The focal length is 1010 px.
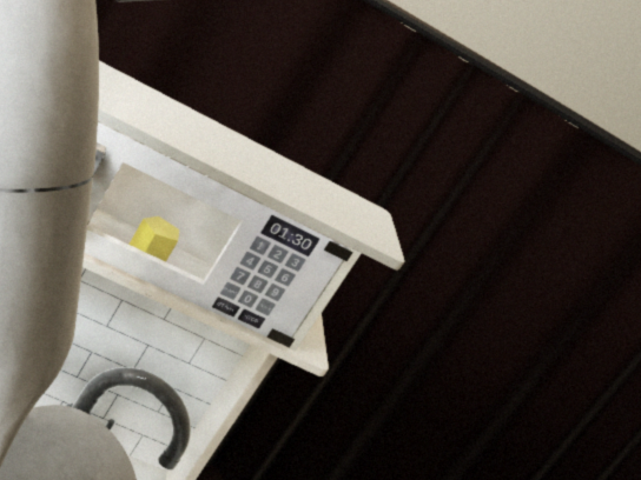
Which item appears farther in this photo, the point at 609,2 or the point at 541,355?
the point at 609,2

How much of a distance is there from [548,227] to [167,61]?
77.1 centimetres

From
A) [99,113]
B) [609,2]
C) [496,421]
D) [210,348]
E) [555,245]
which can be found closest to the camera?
[99,113]

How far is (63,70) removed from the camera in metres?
0.380

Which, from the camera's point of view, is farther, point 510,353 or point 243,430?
point 243,430

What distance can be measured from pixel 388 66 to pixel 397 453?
843mm

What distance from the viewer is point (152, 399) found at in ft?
3.675

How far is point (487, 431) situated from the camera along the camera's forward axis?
2052mm

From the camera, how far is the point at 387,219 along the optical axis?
1036 millimetres

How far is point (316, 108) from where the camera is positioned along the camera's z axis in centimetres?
179.4

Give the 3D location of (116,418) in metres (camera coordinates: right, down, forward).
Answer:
(-0.229, 0.200, 1.129)

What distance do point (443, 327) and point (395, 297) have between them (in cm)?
11.1

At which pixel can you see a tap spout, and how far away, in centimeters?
(176, 448), 106.5 centimeters

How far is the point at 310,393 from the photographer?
2006mm

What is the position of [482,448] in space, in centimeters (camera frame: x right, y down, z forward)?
(33.7, 43.6, 209.9)

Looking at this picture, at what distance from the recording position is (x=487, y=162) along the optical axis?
6.084 ft

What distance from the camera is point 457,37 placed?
2247mm

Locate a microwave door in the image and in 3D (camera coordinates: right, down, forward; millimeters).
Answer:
[242, 239], at (-73, -1, 934)

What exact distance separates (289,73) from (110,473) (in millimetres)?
1276
